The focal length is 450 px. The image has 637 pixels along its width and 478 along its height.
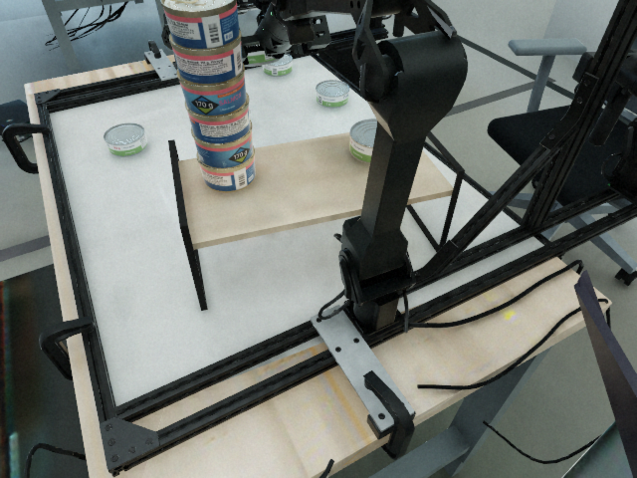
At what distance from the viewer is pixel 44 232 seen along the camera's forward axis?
76.43 inches

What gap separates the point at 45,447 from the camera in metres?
0.529

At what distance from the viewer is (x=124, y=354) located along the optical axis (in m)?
0.642

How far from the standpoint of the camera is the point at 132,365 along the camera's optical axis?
629 mm

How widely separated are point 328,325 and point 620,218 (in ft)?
1.912

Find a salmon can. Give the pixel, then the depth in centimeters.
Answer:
(230, 96), 56.5 centimeters

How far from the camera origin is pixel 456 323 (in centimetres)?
65.9

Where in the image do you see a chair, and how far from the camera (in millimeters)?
[509,134], 1632 millimeters

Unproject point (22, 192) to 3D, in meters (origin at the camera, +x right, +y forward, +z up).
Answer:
(-1.398, 2.126, 0.219)

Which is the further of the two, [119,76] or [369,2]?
[119,76]

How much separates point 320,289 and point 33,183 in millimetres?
2030

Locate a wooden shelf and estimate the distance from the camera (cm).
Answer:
(324,184), 68.7 cm

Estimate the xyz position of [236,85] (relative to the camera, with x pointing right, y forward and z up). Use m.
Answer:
(-0.103, 0.563, 0.192)

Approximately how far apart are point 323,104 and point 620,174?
655 mm

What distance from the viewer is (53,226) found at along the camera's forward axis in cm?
82.3

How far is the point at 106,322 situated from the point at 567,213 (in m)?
0.809

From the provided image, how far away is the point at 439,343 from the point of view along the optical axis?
2.157ft

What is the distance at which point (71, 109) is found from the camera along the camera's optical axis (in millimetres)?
1114

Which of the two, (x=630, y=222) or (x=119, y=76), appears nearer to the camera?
(x=119, y=76)

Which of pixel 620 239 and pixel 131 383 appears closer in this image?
pixel 131 383
